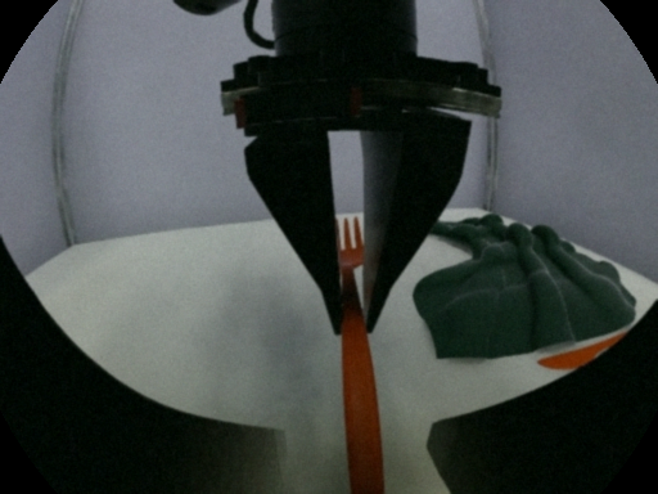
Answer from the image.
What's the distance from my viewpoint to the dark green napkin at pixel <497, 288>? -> about 20.8 centimetres
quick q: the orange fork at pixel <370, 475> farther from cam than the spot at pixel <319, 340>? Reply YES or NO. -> NO
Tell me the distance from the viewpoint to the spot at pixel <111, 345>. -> about 14.2 centimetres
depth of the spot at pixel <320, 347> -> about 16.5 centimetres
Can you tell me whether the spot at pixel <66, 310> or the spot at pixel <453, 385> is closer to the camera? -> the spot at pixel <453, 385>
